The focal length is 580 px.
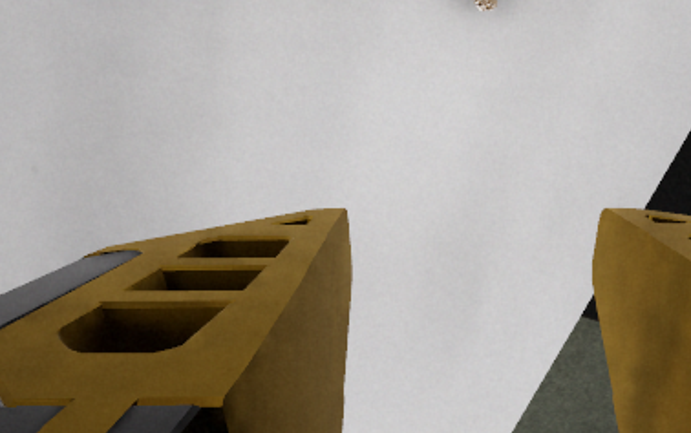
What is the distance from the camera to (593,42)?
5.38 inches

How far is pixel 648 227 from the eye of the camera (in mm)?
72

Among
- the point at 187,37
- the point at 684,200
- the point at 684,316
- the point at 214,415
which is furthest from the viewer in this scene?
the point at 684,200

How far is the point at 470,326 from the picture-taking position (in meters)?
0.183

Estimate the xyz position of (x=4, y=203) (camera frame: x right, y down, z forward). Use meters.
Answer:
(-0.098, -0.004, 0.187)

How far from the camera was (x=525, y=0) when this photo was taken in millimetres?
135

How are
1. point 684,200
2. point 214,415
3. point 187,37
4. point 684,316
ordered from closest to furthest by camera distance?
point 214,415 < point 684,316 < point 187,37 < point 684,200

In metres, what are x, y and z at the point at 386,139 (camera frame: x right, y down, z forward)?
(0.012, -0.021, 0.158)

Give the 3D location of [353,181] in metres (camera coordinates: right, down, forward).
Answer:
(0.003, -0.010, 0.165)

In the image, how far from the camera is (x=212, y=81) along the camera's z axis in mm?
158

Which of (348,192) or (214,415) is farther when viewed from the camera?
(348,192)

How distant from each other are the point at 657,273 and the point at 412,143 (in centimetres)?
9.8

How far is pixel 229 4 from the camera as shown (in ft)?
0.484

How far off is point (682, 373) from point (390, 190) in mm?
112

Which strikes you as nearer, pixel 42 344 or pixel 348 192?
pixel 42 344

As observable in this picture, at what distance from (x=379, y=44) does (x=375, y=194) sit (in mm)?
42

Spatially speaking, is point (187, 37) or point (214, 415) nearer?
point (214, 415)

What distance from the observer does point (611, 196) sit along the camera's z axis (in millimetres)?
155

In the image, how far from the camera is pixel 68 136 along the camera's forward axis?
0.566 ft

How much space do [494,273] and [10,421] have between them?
15.2 cm

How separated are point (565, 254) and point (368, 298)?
2.44 inches

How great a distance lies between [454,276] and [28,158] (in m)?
0.127

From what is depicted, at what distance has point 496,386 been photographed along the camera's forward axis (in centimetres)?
19.4
